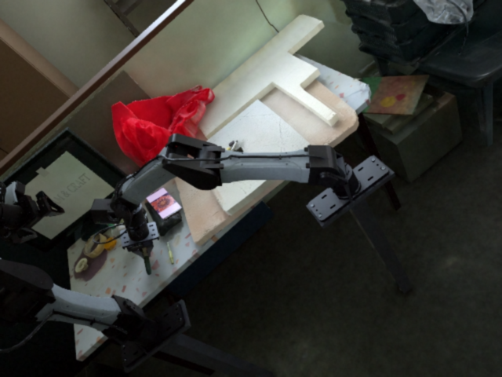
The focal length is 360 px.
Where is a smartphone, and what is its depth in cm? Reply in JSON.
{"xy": [165, 209], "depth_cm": 116.3}
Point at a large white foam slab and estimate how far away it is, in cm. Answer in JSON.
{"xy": [233, 102], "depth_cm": 127.8}
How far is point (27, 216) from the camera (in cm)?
83.7
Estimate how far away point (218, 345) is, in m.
1.57
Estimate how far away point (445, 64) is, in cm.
125.7
